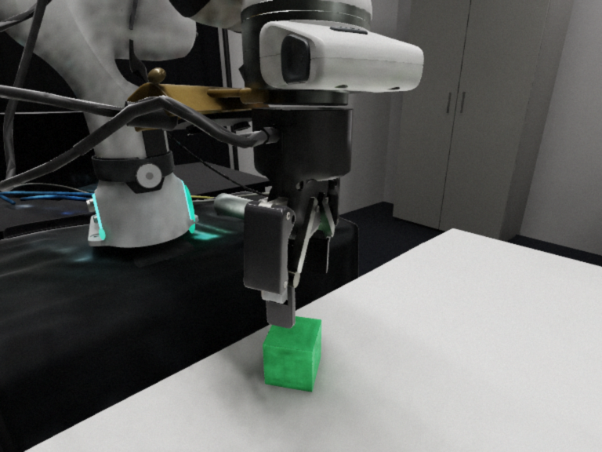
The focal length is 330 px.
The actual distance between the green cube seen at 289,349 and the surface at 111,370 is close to 216 millimeters.
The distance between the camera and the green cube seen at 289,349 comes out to 336 millimeters.
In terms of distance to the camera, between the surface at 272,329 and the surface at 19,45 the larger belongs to the surface at 19,45.
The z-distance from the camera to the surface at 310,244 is 329 millimeters.
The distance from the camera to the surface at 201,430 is 311 millimeters.
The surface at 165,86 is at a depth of 211 millimeters.
